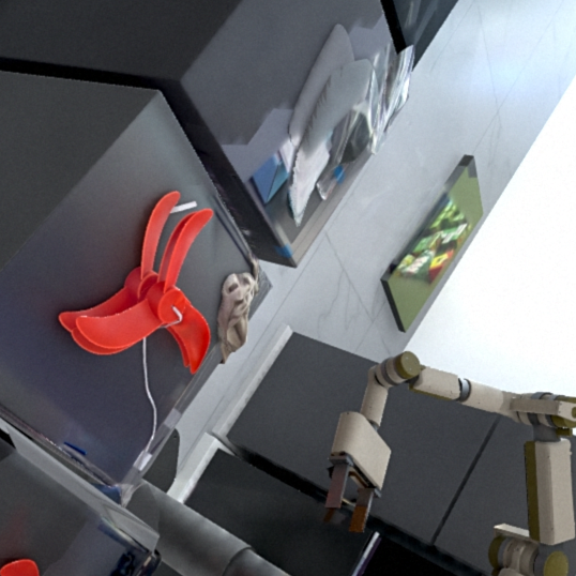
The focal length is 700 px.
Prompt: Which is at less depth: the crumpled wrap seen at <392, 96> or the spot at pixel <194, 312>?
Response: the spot at pixel <194, 312>

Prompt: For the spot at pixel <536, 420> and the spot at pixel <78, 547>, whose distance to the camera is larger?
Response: the spot at pixel <536, 420>

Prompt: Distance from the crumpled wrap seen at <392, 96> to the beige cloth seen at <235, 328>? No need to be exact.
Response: approx. 72 centimetres

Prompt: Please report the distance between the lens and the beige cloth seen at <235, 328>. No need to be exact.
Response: approx. 157 centimetres

